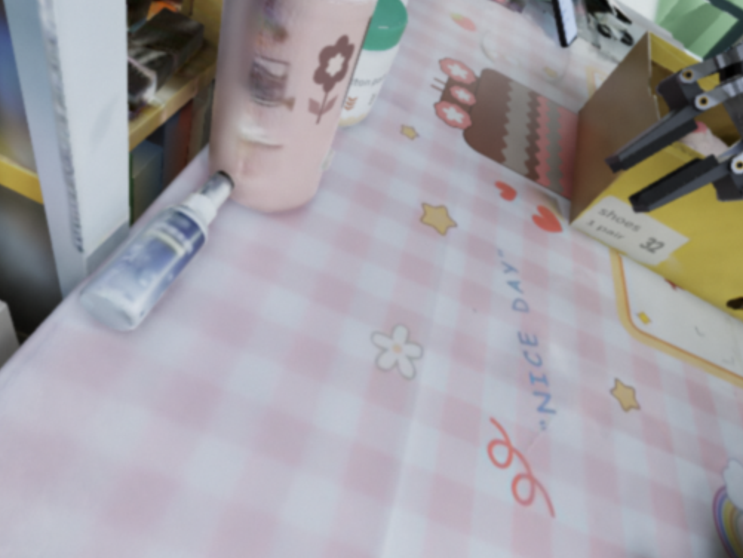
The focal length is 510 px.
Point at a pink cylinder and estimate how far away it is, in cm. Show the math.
Pixel: (284, 52)
Endpoints: (218, 57), (355, 69)
Span in the image = √((355 − 218)² + (69 − 57)²) = 138 px
True span ≈ 8.0 cm
Distance = focal length × true span ÷ span in the image = 510 × 8.0 ÷ 138 = 29.6 cm
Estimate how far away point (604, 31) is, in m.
0.83
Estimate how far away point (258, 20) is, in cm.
26.3
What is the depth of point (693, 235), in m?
0.46
